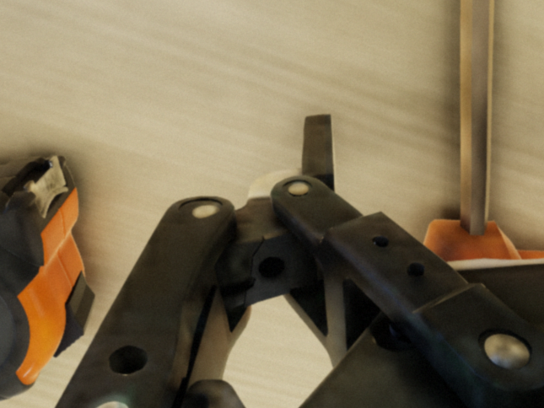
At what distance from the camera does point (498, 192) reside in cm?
18.9

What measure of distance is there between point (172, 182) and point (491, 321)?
0.430 ft

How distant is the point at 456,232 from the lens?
180 millimetres

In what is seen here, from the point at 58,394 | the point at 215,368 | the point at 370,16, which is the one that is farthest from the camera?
the point at 58,394

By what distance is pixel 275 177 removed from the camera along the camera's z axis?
138 millimetres

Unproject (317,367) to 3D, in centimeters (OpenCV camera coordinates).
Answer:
(1.7, 6.0, 23.0)

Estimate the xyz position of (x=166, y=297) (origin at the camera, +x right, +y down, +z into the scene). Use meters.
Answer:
(-0.016, 0.014, 0.098)

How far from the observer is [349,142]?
183 mm

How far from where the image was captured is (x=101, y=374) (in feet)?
0.282

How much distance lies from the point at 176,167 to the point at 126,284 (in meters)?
0.091

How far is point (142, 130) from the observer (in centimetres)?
18.4

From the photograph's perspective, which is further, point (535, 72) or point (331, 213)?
point (535, 72)

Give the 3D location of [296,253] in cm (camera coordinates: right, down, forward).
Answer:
(0.5, 1.0, 12.3)

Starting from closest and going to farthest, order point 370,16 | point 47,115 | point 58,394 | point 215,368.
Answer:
1. point 215,368
2. point 370,16
3. point 47,115
4. point 58,394

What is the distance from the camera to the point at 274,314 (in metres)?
0.218

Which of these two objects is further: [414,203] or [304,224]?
[414,203]

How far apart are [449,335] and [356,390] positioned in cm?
1.4

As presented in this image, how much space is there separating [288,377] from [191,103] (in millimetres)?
112

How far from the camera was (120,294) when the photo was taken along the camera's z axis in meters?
0.100

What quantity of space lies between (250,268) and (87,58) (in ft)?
0.291

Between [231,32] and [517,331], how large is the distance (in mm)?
119

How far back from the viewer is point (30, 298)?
0.580 feet

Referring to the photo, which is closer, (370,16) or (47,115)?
(370,16)
